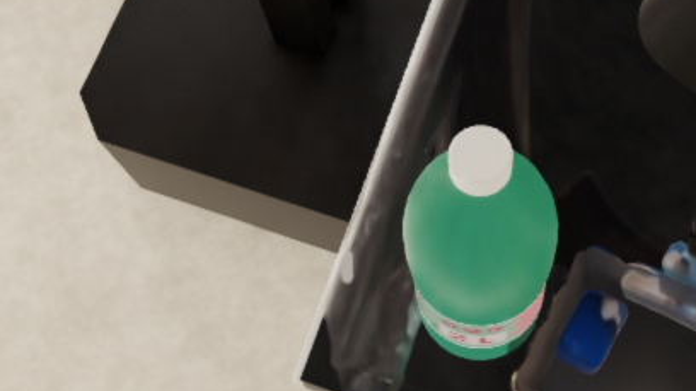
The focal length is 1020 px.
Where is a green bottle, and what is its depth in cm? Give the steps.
Position in the image: (485, 301)
Edge pixels: (406, 255), (554, 255)
Apparent span = 554 - 406 = 148 px
Real span ≈ 8.1 cm
Depth = focal length * real span / apparent span = 1020 * 8.1 / 148 = 55.8 cm
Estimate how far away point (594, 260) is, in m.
0.706
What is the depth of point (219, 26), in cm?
157.2
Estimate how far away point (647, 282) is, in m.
0.683
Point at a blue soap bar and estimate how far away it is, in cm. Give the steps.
Position in the image: (575, 340)
Edge pixels: (572, 366), (610, 295)
Apparent span = sqrt((610 - 572)^2 + (366 - 295)^2) = 81 px
Real span ≈ 5.6 cm
Depth = focal length * real span / apparent span = 1020 * 5.6 / 81 = 70.5 cm
